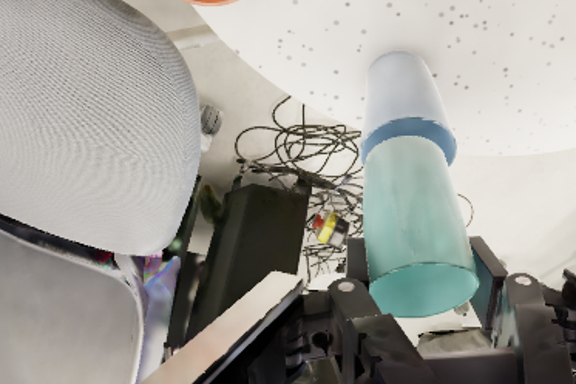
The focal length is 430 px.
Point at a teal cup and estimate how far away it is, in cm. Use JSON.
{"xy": [433, 282], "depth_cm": 17.1}
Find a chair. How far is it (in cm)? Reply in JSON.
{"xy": [107, 101], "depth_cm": 37.9}
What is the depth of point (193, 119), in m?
0.42
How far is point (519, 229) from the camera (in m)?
1.36
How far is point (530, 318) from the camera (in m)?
0.09
